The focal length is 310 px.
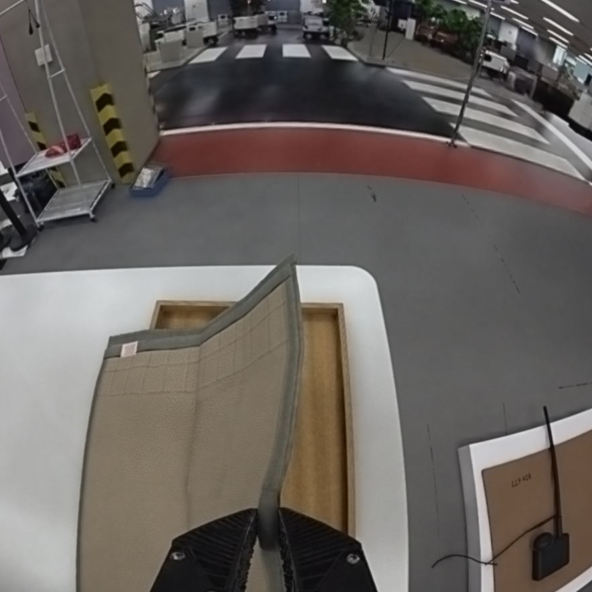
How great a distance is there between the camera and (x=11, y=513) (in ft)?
0.712

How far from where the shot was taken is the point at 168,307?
40.7cm

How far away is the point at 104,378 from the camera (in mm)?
348

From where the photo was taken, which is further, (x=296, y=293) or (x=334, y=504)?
(x=334, y=504)

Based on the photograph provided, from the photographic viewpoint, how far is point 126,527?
22.7 centimetres

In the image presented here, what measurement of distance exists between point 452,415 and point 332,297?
100.1 cm

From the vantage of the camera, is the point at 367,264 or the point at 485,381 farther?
the point at 367,264

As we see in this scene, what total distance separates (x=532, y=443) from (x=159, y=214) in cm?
230.0

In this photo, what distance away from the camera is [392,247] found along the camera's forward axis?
1626 mm

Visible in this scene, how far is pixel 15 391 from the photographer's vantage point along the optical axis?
0.324m

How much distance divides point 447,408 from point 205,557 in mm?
1276

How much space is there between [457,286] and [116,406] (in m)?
1.597

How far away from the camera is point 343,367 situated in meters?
0.361

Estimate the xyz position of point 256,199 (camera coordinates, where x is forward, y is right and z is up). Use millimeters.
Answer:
(1833, -238, 594)

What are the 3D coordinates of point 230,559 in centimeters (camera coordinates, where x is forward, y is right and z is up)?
(8.0, -2.2, -9.4)

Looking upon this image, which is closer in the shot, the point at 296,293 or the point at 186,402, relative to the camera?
the point at 296,293

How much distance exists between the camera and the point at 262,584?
0.119 meters
